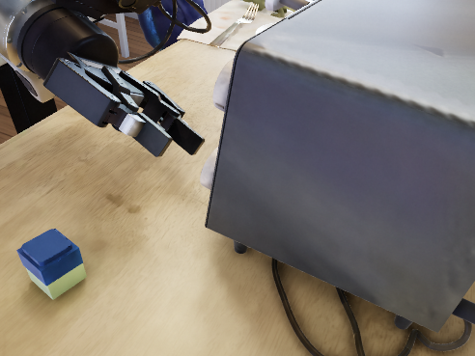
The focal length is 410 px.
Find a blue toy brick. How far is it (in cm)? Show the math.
Position in the image: (52, 245)
Opposite edges: (28, 269), (71, 241)
Apparent span = sqrt((71 - 28)**2 + (269 - 241)**2) = 51 px
Physical span ~ 4.0 cm
Distance = focal length * physical span / apparent span = 410 * 4.0 / 51 = 32.2 cm
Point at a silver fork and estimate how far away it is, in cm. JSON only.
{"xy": [225, 34], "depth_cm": 77.4}
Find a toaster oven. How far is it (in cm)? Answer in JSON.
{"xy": [415, 150], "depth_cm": 25.3}
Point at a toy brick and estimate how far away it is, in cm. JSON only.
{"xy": [50, 289], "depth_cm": 33.1}
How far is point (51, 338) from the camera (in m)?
0.317
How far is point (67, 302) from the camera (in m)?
0.340
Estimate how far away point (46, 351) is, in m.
0.309
